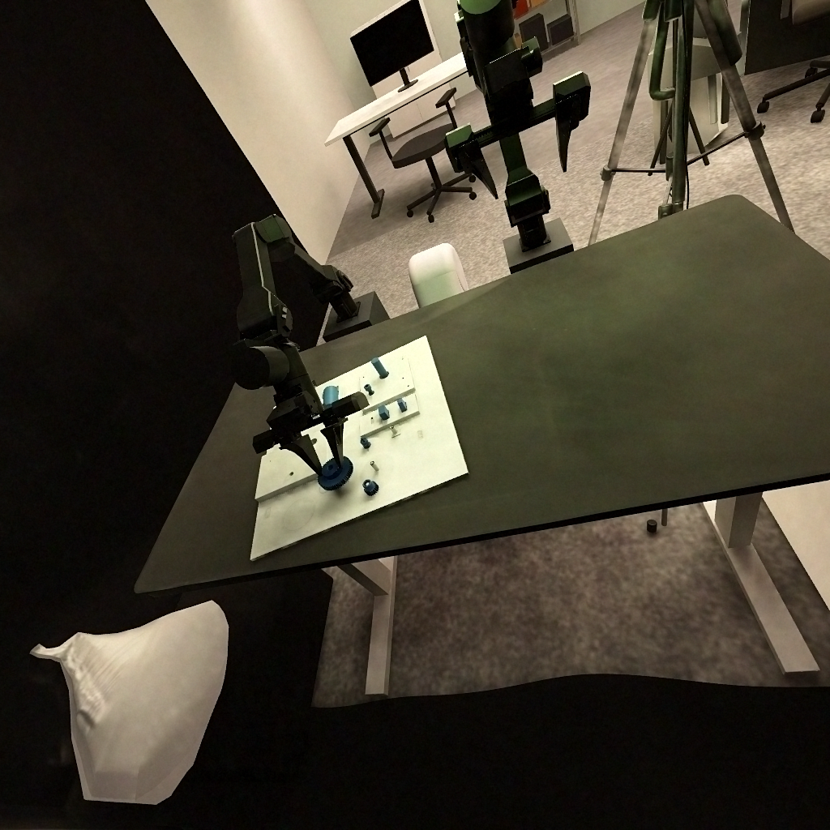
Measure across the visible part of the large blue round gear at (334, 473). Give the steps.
Real size ≈ 6.1 cm
Endpoints: (321, 487), (349, 459)
Size in pixels = √((349 − 321)² + (487 − 459)²) = 40 px
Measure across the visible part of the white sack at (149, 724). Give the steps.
Real size ≈ 42.1 cm
Endpoints: (127, 630), (167, 798)
Size in pixels = √((167 − 127)² + (798 − 630)²) = 173 px
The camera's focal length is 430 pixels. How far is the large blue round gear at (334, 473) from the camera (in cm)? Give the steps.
Depth = focal length × real size / size in pixels = 430 × 6.1 / 40 = 65.6 cm
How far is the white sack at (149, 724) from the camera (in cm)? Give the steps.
Depth = focal length × real size / size in pixels = 430 × 42.1 / 173 = 104.6 cm
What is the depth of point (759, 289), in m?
0.630
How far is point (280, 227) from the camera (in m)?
0.772
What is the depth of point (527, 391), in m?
0.691
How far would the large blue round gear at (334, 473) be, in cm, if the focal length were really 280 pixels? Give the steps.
Depth = focal length × real size / size in pixels = 280 × 6.1 / 40 = 42.7 cm
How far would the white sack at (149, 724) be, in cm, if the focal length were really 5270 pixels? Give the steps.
Depth = focal length × real size / size in pixels = 5270 × 42.1 / 173 = 1282.5 cm
